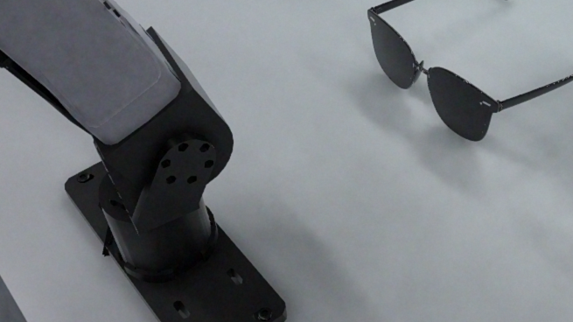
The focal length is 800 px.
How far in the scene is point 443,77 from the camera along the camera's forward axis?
58.5 cm

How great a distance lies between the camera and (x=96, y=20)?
39.8 cm

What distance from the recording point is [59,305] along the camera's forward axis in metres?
0.54

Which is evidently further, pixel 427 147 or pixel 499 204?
pixel 427 147

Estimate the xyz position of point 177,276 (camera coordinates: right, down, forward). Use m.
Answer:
(-0.072, 0.077, 0.535)

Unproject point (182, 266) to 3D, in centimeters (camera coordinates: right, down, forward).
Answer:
(-6.8, 7.0, 53.2)

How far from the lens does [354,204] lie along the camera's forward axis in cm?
57.5

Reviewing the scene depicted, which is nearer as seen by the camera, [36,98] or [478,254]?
[478,254]

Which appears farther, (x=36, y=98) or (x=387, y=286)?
(x=36, y=98)

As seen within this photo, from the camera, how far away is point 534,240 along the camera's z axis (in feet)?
1.76

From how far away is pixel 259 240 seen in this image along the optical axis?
56.2cm

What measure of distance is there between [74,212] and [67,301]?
7.8cm

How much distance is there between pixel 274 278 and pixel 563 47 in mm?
332

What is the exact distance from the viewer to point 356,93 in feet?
2.15

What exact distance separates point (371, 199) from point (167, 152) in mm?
184

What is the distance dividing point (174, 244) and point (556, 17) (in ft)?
1.34

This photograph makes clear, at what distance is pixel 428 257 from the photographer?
535mm
